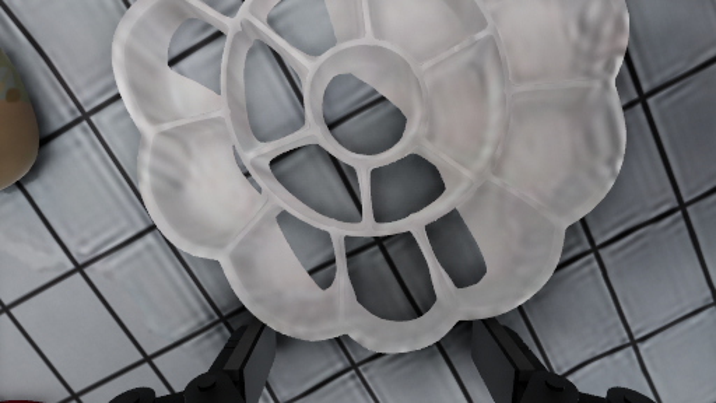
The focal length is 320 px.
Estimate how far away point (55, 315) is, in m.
0.14
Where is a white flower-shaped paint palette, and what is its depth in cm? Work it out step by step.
Position in the image: (537, 90)
Endpoints: (137, 176), (616, 176)
Span in pixels = 616 - 137 = 479 px
Real span ≈ 17.6 cm
Depth = focal length * real span / span in pixels = 320 * 17.6 / 479 = 11.8 cm
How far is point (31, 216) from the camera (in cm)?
12.9
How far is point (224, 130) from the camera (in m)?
0.12
